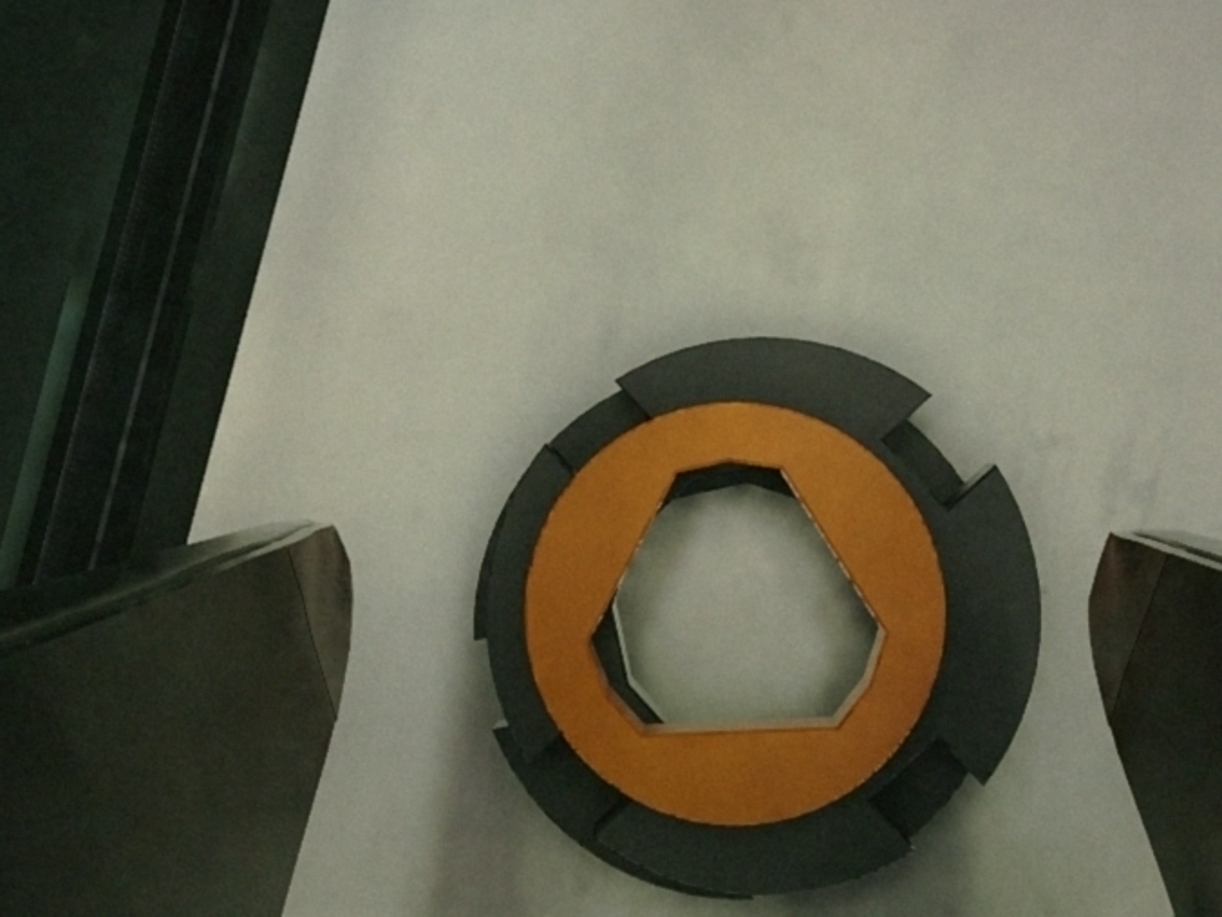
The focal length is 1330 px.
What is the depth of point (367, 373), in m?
0.172
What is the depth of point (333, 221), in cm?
17.3
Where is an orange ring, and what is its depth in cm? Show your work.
Location: (698, 760)
Opposite edges: (524, 614), (945, 614)
Span in pixels = 945 - 524 = 421 px
Physical span ≈ 4.8 cm
Distance from the camera = focal length * physical span / span in pixels = 1330 * 4.8 / 421 = 15.2 cm
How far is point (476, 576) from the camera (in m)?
0.171
